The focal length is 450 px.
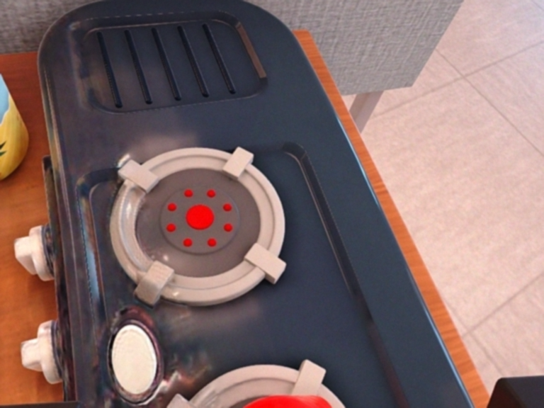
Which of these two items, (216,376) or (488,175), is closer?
(216,376)

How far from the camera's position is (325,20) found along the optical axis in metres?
0.372

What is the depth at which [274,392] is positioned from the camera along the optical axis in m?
0.179

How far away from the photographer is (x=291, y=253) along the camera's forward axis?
8.49 inches

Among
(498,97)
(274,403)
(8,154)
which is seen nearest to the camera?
(274,403)

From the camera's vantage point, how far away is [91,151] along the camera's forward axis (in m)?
0.220

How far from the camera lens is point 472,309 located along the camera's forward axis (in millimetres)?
1064

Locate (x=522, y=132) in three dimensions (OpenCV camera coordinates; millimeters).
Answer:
(783, -225, 1396)

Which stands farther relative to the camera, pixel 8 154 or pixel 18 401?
pixel 8 154

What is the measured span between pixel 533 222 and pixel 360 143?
112.9cm

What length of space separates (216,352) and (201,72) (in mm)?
161

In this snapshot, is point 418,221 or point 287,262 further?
point 418,221

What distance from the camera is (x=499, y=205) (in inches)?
48.64

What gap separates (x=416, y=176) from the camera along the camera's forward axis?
1236 millimetres

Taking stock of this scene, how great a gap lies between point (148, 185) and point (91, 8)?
0.133 metres

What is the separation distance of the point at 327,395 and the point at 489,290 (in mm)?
1058

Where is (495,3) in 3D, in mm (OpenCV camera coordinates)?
(866, -778, 1728)

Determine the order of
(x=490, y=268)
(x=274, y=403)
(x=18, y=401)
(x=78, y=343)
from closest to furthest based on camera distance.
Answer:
(x=274, y=403)
(x=78, y=343)
(x=18, y=401)
(x=490, y=268)

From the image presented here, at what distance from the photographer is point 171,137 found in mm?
233

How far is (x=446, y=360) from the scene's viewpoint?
199 millimetres

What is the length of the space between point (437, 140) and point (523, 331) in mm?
563

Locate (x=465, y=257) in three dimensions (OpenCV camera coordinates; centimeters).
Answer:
(49.0, 13.6, 113.2)

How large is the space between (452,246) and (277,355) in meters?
1.058
